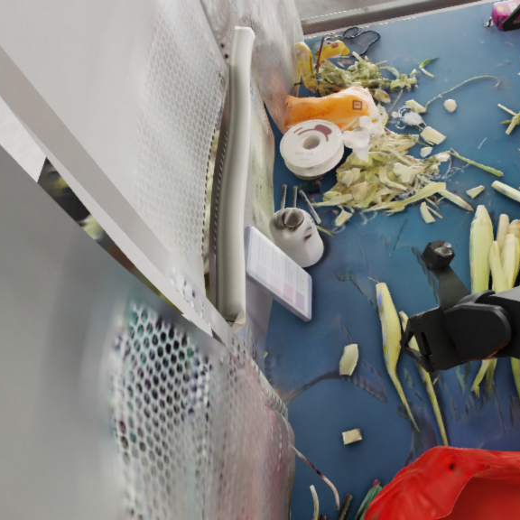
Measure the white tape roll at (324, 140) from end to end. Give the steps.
Actual span ≈ 11.4 cm
Endpoints: (280, 148), (343, 148)
Apparent span = 343 − 280 = 63 px
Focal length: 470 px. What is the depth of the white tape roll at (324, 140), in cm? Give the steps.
Depth = focal length × actual span / apparent span = 470 × 11.4 / 63 = 85.0 cm
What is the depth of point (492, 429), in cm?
58.6
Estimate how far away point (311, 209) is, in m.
0.813
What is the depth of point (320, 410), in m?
0.637
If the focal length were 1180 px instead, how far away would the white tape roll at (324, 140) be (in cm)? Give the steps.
Depth = focal length × actual span / apparent span = 1180 × 11.4 / 63 = 213.5 cm
